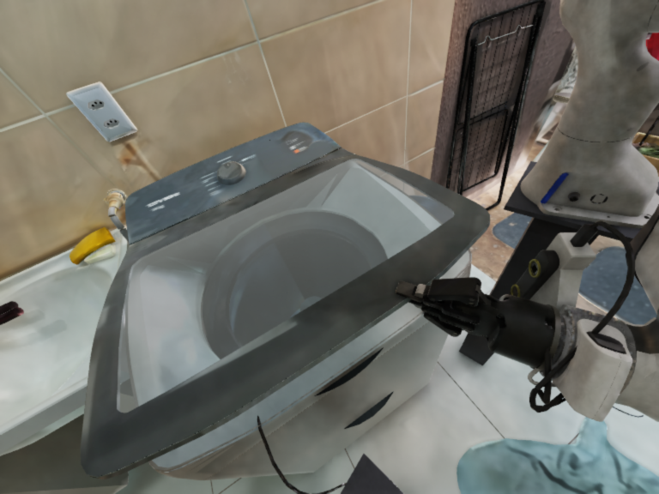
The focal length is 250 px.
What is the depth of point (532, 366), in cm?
28.2
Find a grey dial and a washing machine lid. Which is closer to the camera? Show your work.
Grey dial: at (226, 171), depth ≈ 68.0 cm
Washing machine lid: at (292, 251), depth ≈ 45.0 cm
Compare the depths: 45.0 < 68.0
Closer to the camera: washing machine lid
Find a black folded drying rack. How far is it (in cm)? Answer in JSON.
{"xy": [529, 61], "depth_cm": 130.0}
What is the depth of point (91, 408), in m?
0.322
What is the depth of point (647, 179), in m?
0.437
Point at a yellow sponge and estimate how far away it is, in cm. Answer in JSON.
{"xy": [87, 242], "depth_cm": 74.9}
